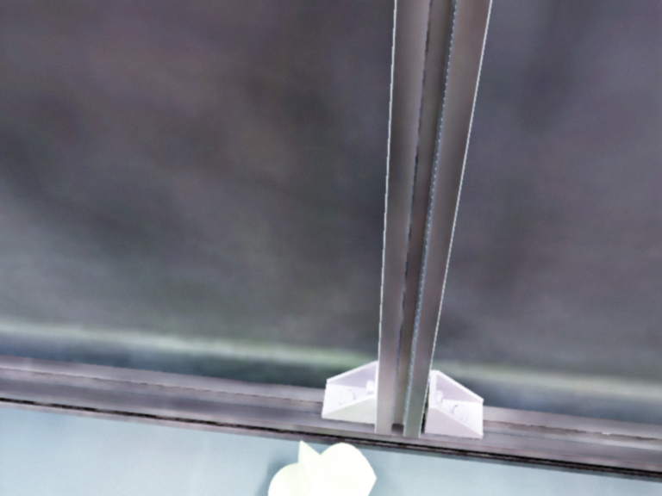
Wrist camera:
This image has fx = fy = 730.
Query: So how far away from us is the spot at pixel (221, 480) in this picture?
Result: 33.5 cm
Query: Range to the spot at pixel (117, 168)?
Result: 24.6 cm
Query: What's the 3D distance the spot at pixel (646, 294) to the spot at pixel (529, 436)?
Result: 9.9 cm
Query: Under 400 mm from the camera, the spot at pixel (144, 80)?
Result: yes
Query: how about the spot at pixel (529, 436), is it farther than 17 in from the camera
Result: no
